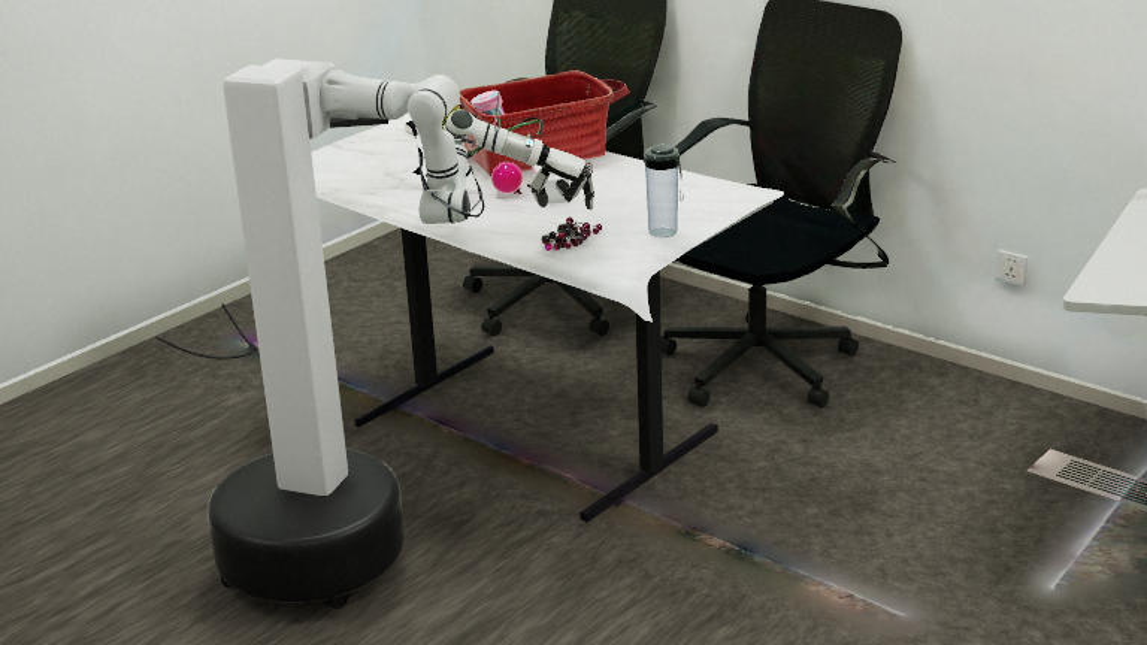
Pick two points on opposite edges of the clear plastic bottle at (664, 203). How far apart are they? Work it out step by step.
True size ≈ 21.8 cm
Endpoints: (661, 144), (667, 237)
Size in pixels = √((667 - 661)² + (237 - 144)²) = 93 px
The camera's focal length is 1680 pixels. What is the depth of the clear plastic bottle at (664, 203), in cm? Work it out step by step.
Depth = focal length · true size / size in pixels = 1680 · 21.8 / 93 = 393.8 cm
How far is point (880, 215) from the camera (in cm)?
484.8
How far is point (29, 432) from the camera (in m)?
4.706
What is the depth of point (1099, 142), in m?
4.324
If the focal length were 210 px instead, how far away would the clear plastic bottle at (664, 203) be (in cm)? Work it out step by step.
Depth = focal length · true size / size in pixels = 210 · 21.8 / 93 = 49.2 cm
